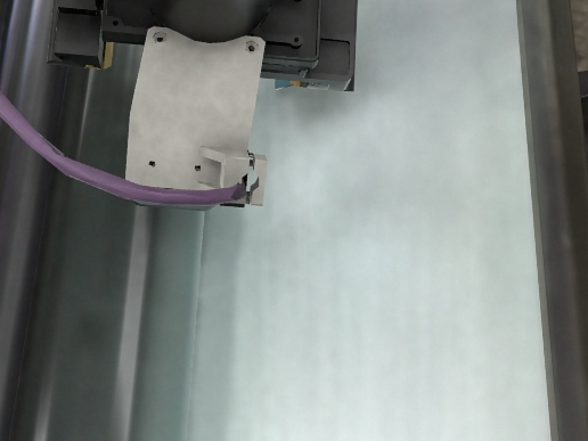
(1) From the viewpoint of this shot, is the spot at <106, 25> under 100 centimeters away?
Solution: yes
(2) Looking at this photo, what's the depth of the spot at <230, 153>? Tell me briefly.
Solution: Looks like 41.7 centimeters.
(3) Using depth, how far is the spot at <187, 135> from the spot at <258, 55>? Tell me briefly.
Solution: Straight line: 4.7 centimeters.
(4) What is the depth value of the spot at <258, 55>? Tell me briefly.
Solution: Maybe 43.2 centimeters.
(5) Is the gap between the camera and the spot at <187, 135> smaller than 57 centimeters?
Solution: yes
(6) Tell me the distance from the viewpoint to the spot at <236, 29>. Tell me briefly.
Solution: The camera is 42.5 centimeters from the spot at <236, 29>.
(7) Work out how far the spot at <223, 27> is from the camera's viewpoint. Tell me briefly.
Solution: Roughly 41.9 centimeters.
